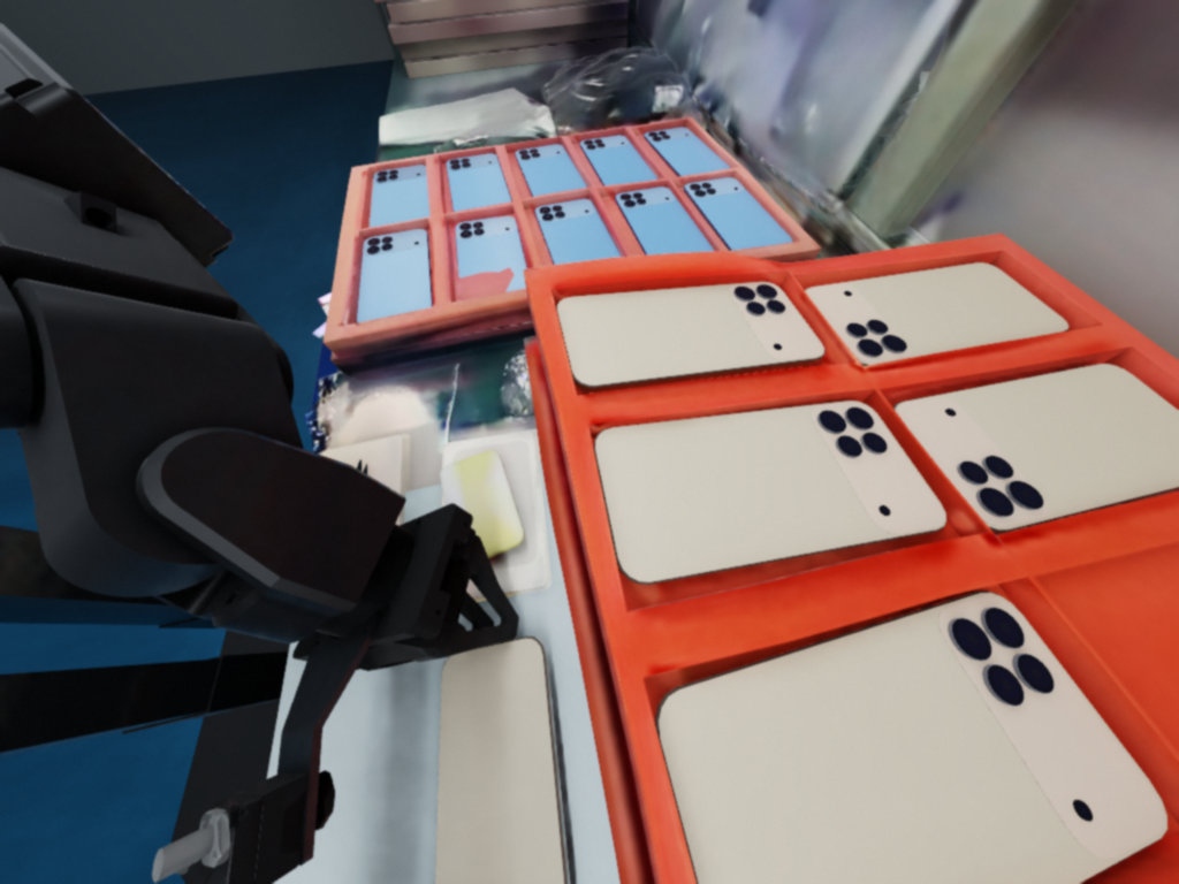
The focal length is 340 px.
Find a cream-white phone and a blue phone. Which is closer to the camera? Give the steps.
Cream-white phone: pixel (871, 327), depth ≈ 22.9 cm
Blue phone: pixel (393, 193), depth ≈ 48.9 cm
Comparison: 22.9 < 48.9
Closer to the camera: cream-white phone
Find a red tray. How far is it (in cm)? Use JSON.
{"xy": [472, 314], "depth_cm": 35.5}
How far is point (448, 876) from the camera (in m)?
0.187
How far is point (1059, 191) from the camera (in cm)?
28.9
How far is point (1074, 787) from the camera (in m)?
0.119
